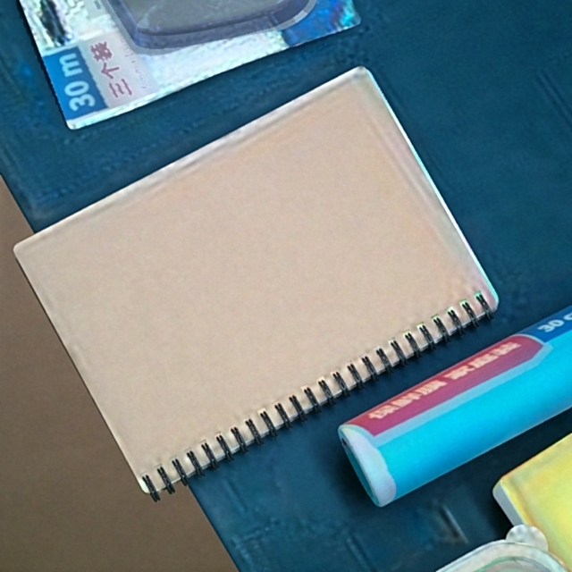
- Compute the depth of the point at (245, 63) in camera coordinates. I need it in centimeters. Round it. Answer in JSON.
- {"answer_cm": 96}
- Compute the depth of the brown spiral notebook at (147, 307) in camera coordinates. I need it in centimeters. Round it. Answer in JSON.
- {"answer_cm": 92}
- Compute the depth of the point at (370, 177) in camera coordinates. I need it in centimeters. Round it. Answer in JSON.
- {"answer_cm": 93}
- Compute the depth of the point at (90, 252) in camera coordinates. I need it in centimeters. Round it. Answer in JSON.
- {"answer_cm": 92}
